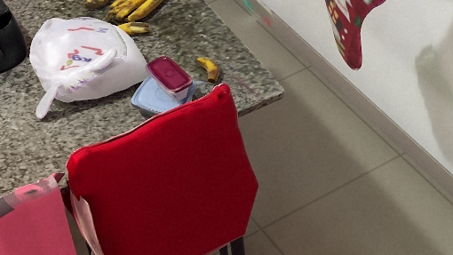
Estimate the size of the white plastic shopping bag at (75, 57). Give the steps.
Real size ≈ 23.9 cm
Opposite edges: (34, 72), (132, 38)
Size in pixels = √((132 - 34)² + (72 - 38)²) = 104 px
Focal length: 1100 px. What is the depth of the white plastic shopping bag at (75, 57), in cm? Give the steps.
Distance from the camera = focal length × real size / size in pixels = 1100 × 23.9 / 104 = 252.8 cm
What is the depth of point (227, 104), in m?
2.267
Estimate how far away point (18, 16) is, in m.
2.807
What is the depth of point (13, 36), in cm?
262.9
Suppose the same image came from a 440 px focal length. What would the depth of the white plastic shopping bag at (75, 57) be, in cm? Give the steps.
Distance from the camera = focal length × real size / size in pixels = 440 × 23.9 / 104 = 101.1 cm
